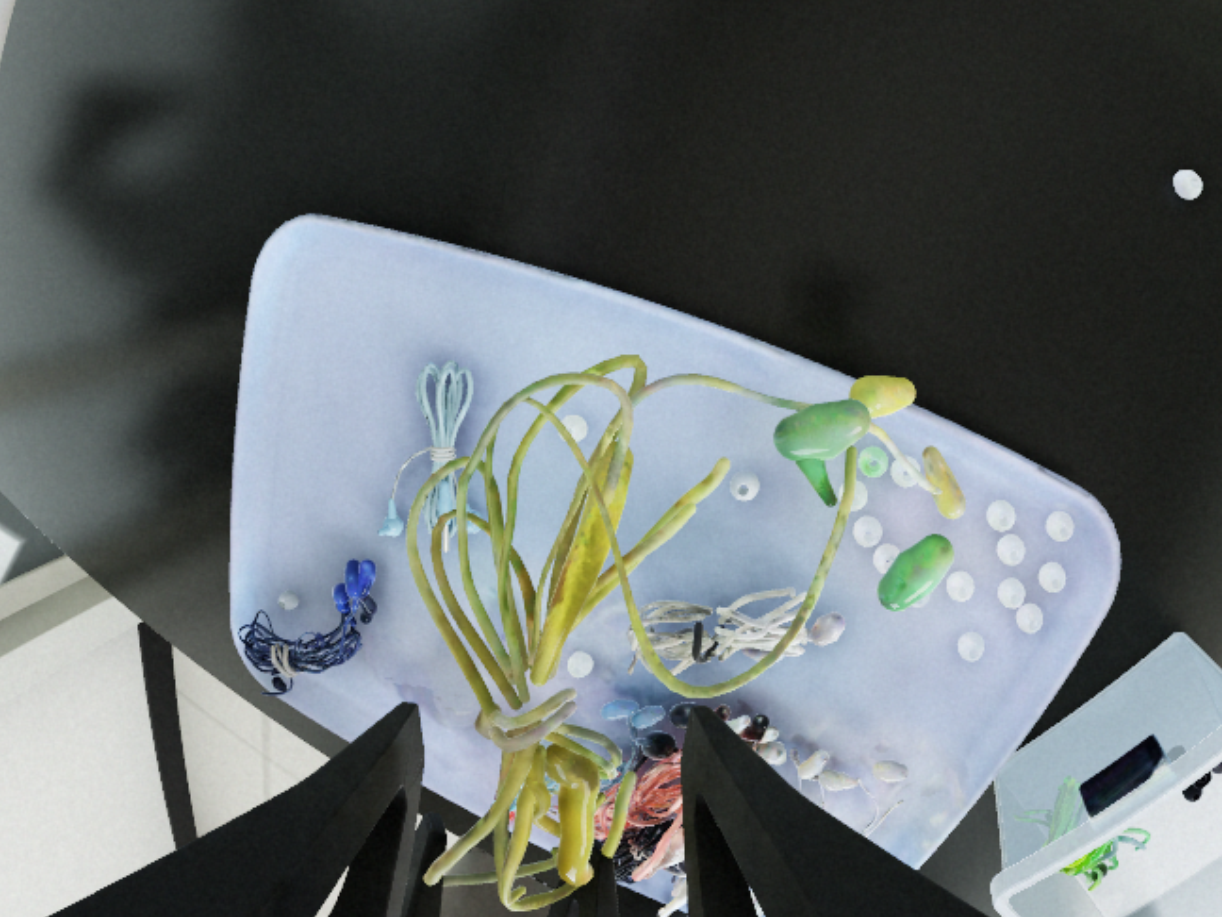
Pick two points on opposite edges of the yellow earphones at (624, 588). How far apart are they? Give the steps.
Real span ≈ 4.7 cm
Endpoints: (479, 439), (726, 692)
Span in pixels = √((726 - 479)² + (692 - 439)²) = 354 px
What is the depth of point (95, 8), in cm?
26.4
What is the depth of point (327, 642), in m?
0.313
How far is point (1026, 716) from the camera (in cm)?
21.2
